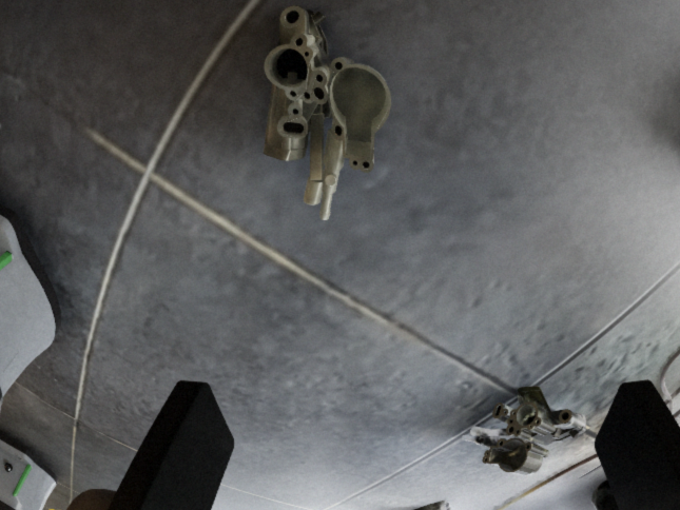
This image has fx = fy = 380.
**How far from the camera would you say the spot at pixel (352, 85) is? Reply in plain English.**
The spot at pixel (352, 85) sits about 18.6 cm away.

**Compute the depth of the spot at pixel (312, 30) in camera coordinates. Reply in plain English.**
17.6 cm, roughly.

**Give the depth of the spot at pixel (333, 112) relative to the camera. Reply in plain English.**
Somewhere near 17.4 cm.

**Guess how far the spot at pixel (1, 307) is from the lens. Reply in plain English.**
Roughly 21.7 cm from the viewpoint.

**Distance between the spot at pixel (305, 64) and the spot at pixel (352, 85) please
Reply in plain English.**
Roughly 3.0 cm in a straight line.

